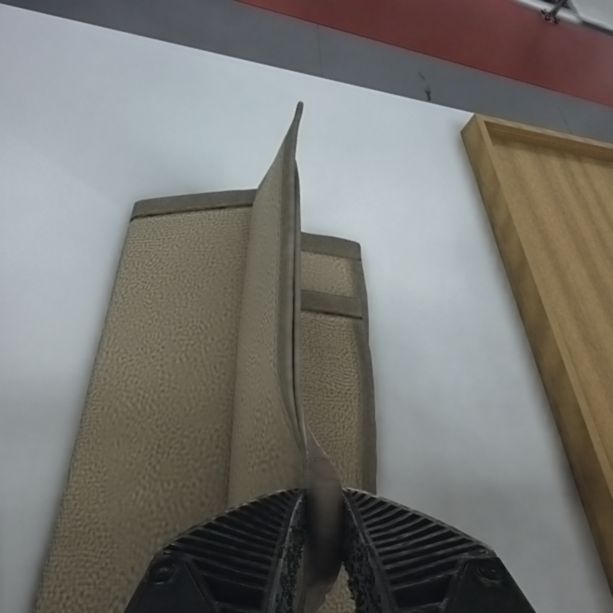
The camera sees the wooden tray wall seen at column 496, row 183 at a depth of 16.1 inches.
Comparing pixel column 235, row 524 and pixel column 109, row 178, the more distant object is pixel column 109, row 178.
The z-distance from the camera to pixel column 164, row 112 is 13.9 inches.
The depth of pixel column 449, row 567 is 3.5 inches.
Of pixel column 270, row 571 and pixel column 547, row 373, the shallower in depth is pixel column 270, row 571.
Pixel column 452, row 583 is at a depth of 3.3 inches.
